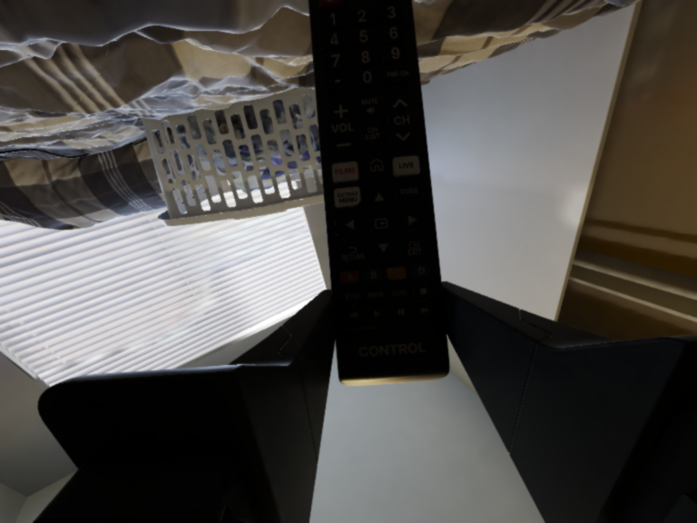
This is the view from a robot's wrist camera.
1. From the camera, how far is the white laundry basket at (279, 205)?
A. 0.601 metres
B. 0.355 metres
A. 0.601 metres
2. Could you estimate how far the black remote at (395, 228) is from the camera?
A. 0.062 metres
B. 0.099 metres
B. 0.099 metres
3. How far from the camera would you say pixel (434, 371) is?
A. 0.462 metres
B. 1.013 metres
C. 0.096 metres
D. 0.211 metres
C. 0.096 metres
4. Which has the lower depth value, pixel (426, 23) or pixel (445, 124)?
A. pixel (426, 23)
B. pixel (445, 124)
A. pixel (426, 23)
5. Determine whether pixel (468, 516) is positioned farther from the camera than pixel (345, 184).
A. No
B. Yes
B. Yes
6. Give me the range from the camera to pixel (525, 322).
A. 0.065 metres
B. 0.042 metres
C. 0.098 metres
A. 0.065 metres
